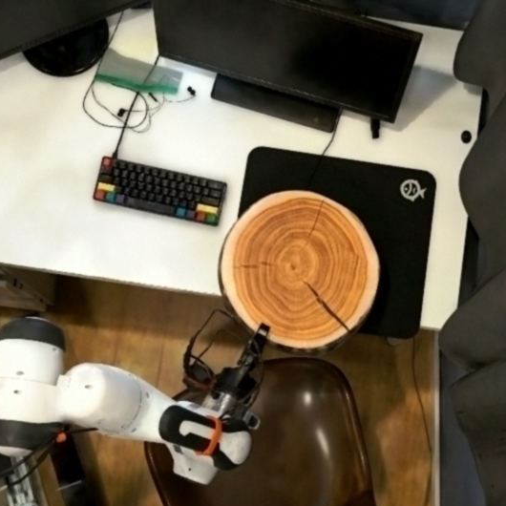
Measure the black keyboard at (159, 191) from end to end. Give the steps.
True span ≈ 29.4 cm
Opposite edges: (97, 177), (222, 205)
Apparent span = √((222 - 97)² + (205 - 177)²) = 128 px
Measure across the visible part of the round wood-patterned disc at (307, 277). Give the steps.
True span ≈ 34.9 cm
Opposite edges: (230, 228), (368, 316)
Apparent span = √((368 - 230)² + (316 - 228)²) = 164 px
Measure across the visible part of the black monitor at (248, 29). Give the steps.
True span ≈ 57.0 cm
Opposite edges: (151, 1), (409, 77)
Apparent span = √((409 - 151)² + (77 - 1)²) = 269 px
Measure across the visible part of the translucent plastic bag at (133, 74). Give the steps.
True span ≈ 19.4 cm
Opposite edges: (101, 63), (177, 89)
Apparent span = √((177 - 101)² + (89 - 63)²) = 80 px
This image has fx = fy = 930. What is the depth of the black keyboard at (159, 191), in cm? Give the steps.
Depth = focal length × true span / apparent span = 930 × 29.4 / 128 = 213.6 cm
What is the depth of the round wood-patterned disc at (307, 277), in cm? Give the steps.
Depth = focal length × true span / apparent span = 930 × 34.9 / 164 = 197.9 cm
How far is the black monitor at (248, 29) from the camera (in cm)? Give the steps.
Depth = focal length × true span / apparent span = 930 × 57.0 / 269 = 197.1 cm
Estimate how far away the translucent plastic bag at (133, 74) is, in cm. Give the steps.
Depth = focal length × true span / apparent span = 930 × 19.4 / 80 = 225.5 cm
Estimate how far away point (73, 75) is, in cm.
223.6
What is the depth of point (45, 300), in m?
2.767
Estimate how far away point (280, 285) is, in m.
1.973
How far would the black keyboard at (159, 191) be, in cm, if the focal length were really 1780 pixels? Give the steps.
Depth = focal length × true span / apparent span = 1780 × 29.4 / 128 = 408.8 cm
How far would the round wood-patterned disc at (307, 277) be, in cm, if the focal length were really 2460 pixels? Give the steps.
Depth = focal length × true span / apparent span = 2460 × 34.9 / 164 = 523.5 cm
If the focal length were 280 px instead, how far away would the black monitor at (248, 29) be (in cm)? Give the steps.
Depth = focal length × true span / apparent span = 280 × 57.0 / 269 = 59.3 cm
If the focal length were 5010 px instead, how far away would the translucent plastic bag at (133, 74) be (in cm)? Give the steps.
Depth = focal length × true span / apparent span = 5010 × 19.4 / 80 = 1214.9 cm
